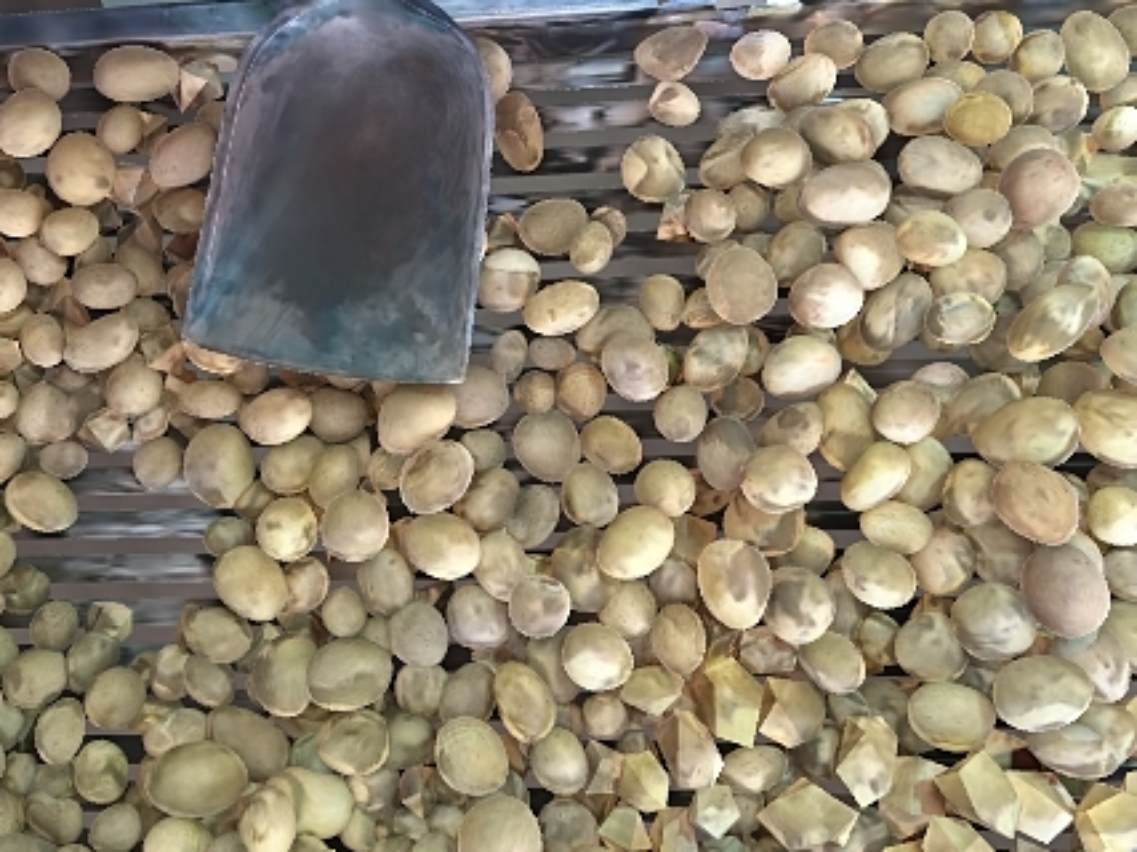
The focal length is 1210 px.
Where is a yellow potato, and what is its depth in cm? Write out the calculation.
Pixel: (736, 568)
Endpoints: (734, 540), (734, 628)
Size in the image = 628 - 540 = 88 px
True size: about 5.5 cm
Depth = focal length * true size / size in the image = 1210 * 5.5 / 88 = 75.6 cm
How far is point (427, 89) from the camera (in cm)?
82.4
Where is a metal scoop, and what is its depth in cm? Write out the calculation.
Pixel: (310, 232)
Endpoints: (213, 158), (486, 200)
Size in the image = sqrt((486 - 213)^2 + (200 - 158)^2) = 276 px
True size: about 18.0 cm
Depth = focal length * true size / size in the image = 1210 * 18.0 / 276 = 78.9 cm
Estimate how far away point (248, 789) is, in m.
0.796
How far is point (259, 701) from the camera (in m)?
0.799
